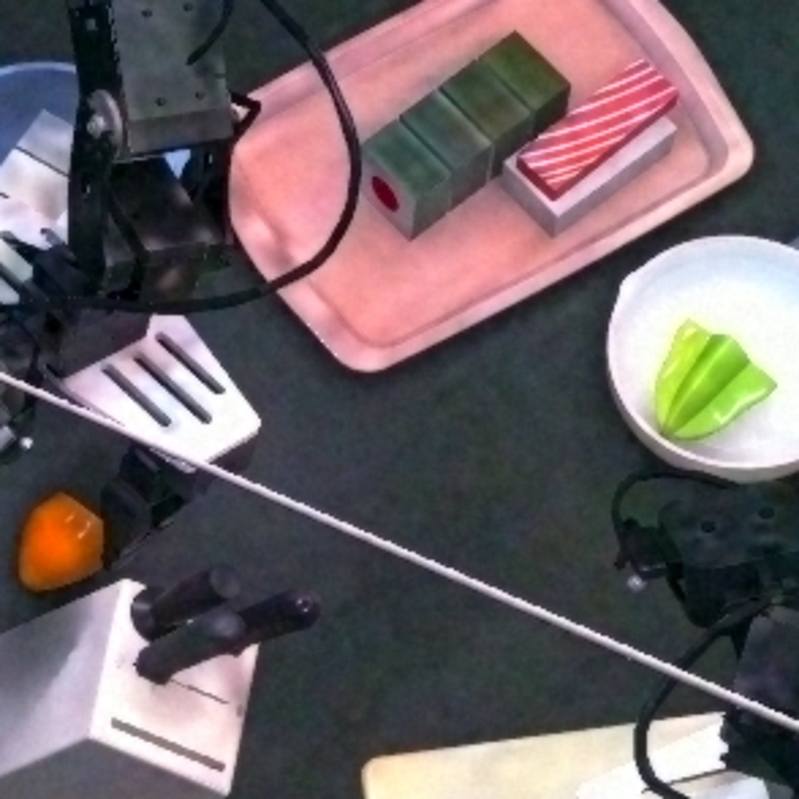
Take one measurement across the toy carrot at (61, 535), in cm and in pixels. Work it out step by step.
Real size ~ 4.0 cm
Edge pixels: (61, 492), (61, 586)
Size in the image = 586 - 492 = 94 px
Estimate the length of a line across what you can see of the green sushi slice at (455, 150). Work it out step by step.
Real size ~ 5.0 cm
Edge pixels: (425, 95), (478, 191)
Size in the image = sqrt((478 - 425)**2 + (191 - 95)**2) = 110 px
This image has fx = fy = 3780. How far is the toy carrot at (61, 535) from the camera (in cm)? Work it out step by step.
Distance = focal length * real size / size in the image = 3780 * 4.0 / 94 = 160.9 cm
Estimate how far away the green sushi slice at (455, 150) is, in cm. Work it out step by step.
Distance = focal length * real size / size in the image = 3780 * 5.0 / 110 = 171.8 cm
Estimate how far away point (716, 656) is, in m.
1.61
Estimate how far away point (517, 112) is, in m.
1.68
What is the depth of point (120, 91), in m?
1.39
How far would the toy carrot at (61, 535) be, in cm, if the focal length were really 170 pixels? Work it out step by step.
Distance = focal length * real size / size in the image = 170 * 4.0 / 94 = 7.2 cm
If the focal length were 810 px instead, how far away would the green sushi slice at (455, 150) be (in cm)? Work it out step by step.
Distance = focal length * real size / size in the image = 810 * 5.0 / 110 = 36.8 cm
